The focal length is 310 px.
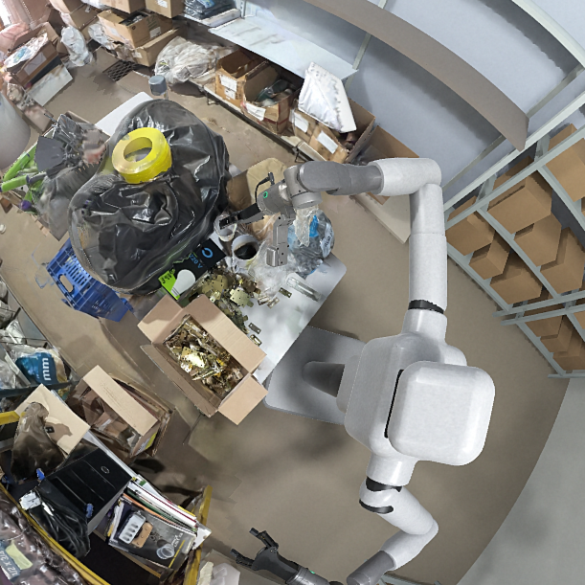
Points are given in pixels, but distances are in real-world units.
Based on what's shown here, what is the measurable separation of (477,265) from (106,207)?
7.080 feet

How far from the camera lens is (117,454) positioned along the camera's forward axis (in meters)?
1.187

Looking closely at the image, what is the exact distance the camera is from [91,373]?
1205 mm

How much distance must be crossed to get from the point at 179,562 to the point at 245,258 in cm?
118.4

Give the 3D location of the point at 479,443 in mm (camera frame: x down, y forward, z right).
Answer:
(207, 333, 254)

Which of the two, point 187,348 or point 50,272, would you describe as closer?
point 187,348

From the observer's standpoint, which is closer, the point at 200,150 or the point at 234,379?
the point at 200,150

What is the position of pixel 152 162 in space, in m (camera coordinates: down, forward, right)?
(-0.303, 0.626, -0.327)

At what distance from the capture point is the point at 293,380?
5.091 feet

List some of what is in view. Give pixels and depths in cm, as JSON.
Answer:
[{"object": "open cardboard box", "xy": [244, 393], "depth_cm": 75.6}, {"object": "magazine", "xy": [144, 492], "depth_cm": 92.5}, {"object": "black computer tower", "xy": [95, 476], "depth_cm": 77.7}, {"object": "big black plastic bag", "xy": [186, 209], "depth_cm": 71.4}]

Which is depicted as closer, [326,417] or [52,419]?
[52,419]

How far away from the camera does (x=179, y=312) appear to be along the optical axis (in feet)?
2.530

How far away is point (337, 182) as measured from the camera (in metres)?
0.538

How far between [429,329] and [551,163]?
1177 mm

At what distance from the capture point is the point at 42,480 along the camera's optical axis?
1.834 ft

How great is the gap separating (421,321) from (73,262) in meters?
1.466

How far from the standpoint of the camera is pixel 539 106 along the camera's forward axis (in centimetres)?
98.7

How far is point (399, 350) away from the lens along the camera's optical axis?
1.867ft
